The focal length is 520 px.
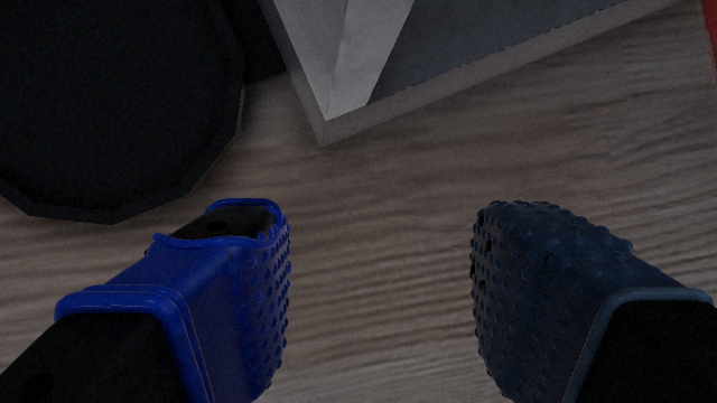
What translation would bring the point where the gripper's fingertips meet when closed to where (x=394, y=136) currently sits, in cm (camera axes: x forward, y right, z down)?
(10.8, 1.0, -2.8)

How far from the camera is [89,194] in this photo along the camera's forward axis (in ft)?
0.57

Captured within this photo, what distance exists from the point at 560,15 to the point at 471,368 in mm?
122

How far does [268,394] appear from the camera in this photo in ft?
0.60

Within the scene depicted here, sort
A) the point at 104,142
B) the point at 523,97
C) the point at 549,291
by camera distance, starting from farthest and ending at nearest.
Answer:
1. the point at 523,97
2. the point at 104,142
3. the point at 549,291

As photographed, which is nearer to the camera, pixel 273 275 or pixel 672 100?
pixel 273 275

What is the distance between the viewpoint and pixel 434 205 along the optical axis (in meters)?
0.19

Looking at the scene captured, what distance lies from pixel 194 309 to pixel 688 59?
0.723 ft

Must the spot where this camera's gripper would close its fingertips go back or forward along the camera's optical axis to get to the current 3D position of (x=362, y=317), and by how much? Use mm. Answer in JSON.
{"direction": "forward", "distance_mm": 103}

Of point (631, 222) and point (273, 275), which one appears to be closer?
point (273, 275)

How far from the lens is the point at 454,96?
19.5 cm

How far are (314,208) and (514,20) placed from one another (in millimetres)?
90

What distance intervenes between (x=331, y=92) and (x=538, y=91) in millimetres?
117

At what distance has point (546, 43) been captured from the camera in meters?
0.16

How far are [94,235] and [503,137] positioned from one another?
150mm

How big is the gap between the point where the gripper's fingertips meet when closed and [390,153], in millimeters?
110

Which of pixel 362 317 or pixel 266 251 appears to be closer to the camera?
pixel 266 251

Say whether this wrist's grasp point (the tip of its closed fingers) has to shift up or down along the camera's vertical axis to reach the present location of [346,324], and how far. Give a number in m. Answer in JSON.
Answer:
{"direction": "down", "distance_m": 0.039}

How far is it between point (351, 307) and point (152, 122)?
93 mm

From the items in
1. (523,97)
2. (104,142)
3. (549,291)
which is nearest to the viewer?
(549,291)

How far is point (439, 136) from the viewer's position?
0.19m

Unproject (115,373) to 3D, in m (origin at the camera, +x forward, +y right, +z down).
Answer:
(0.045, -0.021, 0.015)

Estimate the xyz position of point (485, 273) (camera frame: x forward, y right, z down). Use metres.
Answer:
(0.072, 0.018, 0.010)

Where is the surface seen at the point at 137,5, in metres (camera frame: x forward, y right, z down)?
(0.179, -0.076, -0.067)

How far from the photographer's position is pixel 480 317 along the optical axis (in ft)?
0.25

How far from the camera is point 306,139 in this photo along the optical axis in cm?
18.9

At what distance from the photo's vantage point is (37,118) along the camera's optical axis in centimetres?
17.4
